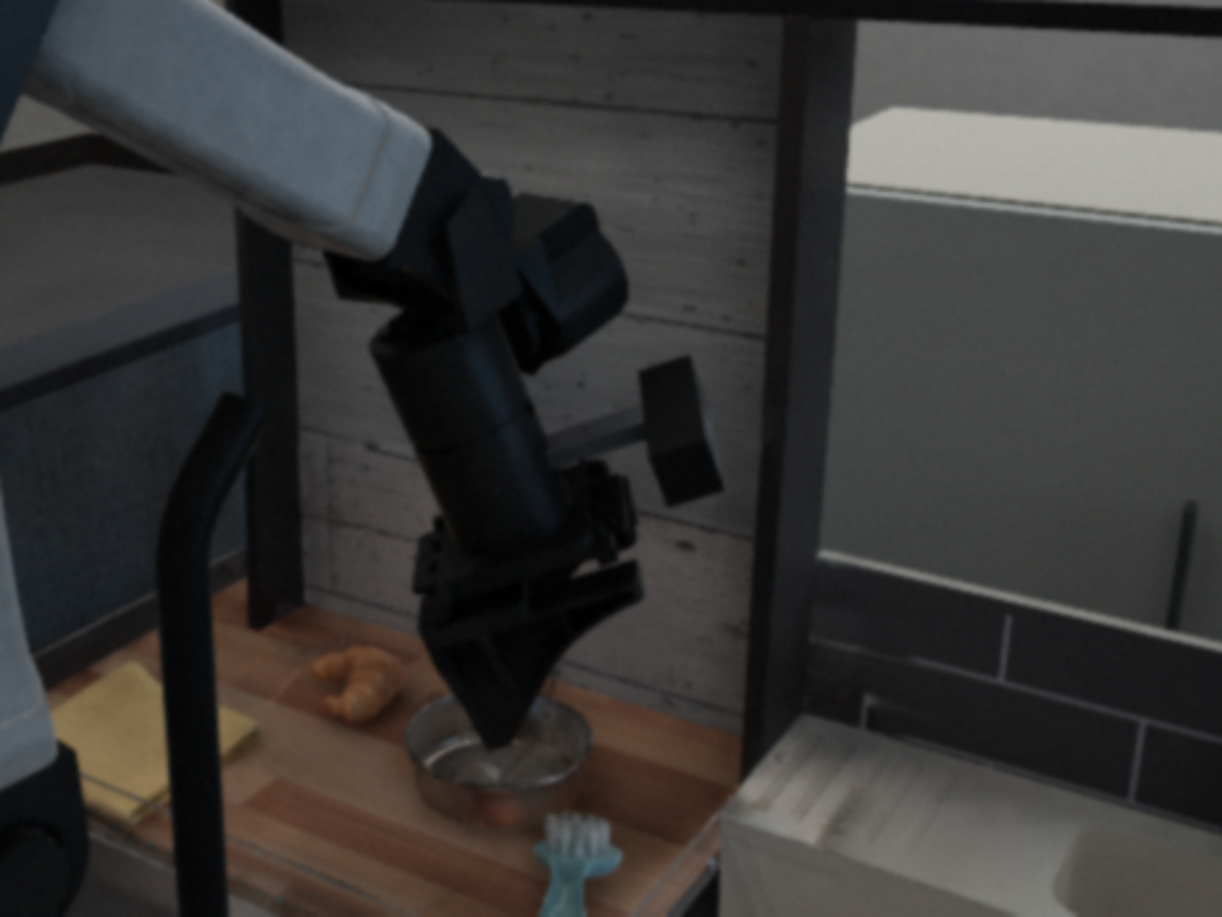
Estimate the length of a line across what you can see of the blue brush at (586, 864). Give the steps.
Real span ≈ 3.5 cm
Edges: (541, 864), (617, 864)
Apparent span = 617 - 541 = 76 px
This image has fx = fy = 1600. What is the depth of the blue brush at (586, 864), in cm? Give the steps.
Depth = focal length × real span / apparent span = 1600 × 3.5 / 76 = 73.7 cm
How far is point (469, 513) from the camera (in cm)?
69.7
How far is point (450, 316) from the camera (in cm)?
64.7
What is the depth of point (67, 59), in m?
0.494
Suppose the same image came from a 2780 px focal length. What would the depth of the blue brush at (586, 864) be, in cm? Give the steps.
Depth = focal length × real span / apparent span = 2780 × 3.5 / 76 = 128.0 cm
